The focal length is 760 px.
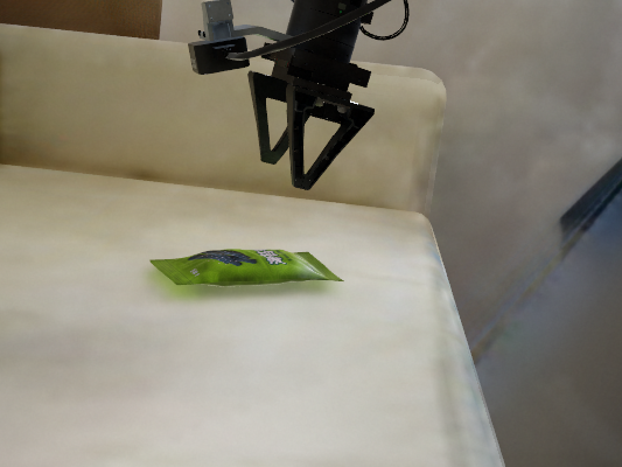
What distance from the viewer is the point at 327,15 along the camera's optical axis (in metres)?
0.59

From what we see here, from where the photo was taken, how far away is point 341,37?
602 mm

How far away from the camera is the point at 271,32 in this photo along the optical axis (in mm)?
588

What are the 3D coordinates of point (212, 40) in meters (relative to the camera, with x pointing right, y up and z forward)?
(-0.074, 0.147, 0.579)

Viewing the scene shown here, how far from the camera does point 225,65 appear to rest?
0.60m

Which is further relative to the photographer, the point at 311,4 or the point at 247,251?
the point at 247,251

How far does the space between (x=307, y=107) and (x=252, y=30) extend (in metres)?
0.08

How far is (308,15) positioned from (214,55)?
0.08m

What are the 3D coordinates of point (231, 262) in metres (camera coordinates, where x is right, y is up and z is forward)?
(-0.065, -0.024, 0.628)

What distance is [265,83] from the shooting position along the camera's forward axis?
0.67 meters

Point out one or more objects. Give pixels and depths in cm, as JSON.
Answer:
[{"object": "green seaweed snack pack", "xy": [226, 265], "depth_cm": 62.0}]

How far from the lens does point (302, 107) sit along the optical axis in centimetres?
57.0

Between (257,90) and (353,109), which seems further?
(257,90)

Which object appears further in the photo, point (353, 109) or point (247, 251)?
point (247, 251)

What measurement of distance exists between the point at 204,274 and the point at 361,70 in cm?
20.2

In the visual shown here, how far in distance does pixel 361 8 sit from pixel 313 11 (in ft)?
0.44

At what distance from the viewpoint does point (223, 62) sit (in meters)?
0.59

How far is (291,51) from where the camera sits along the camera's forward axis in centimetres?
58.2
